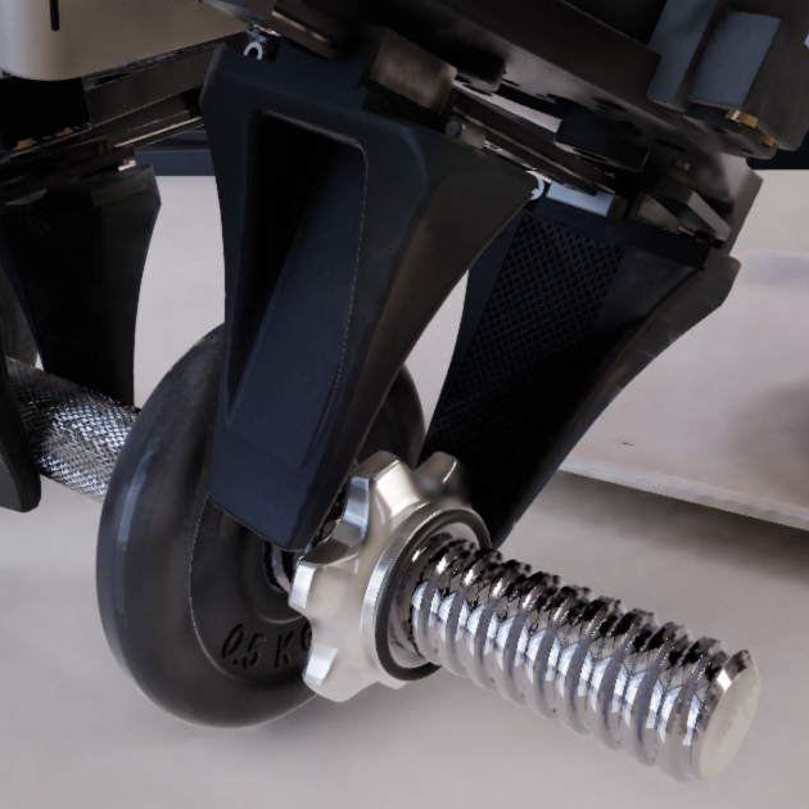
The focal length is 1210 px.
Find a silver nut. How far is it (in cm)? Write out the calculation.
Pixel: (351, 588)
Edge pixels: (333, 701), (436, 452)
Size in pixels = sqrt((436 - 333)^2 + (701 - 452)^2) = 269 px
Real size: about 5.4 cm
Distance = focal length * real size / size in pixels = 1210 * 5.4 / 269 = 24.3 cm
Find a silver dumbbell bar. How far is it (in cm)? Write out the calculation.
Pixel: (574, 631)
Edge pixels: (547, 719), (597, 597)
Size in pixels = sqrt((597 - 547)^2 + (719 - 597)^2) = 132 px
Real size: about 2.4 cm
Distance = focal length * real size / size in pixels = 1210 * 2.4 / 132 = 22.0 cm
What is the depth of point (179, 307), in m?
0.510
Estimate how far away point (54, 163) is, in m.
0.282
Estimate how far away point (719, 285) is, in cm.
23.6
